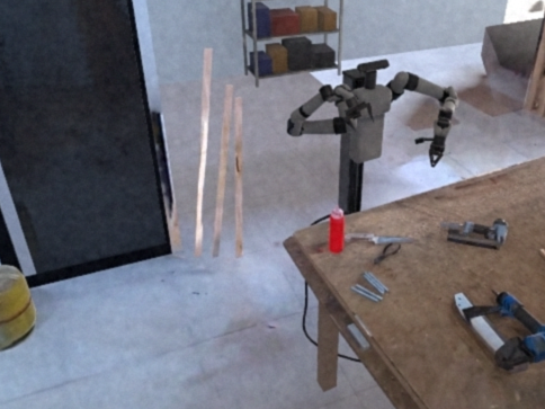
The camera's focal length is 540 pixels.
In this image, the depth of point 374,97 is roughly 263 centimetres.
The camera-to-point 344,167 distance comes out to 305 centimetres.
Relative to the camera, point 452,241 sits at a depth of 215 centimetres.
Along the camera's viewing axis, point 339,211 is 204 centimetres out.
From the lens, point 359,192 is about 312 centimetres away.
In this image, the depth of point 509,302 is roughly 178 centimetres.
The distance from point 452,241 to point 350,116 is 72 centimetres.
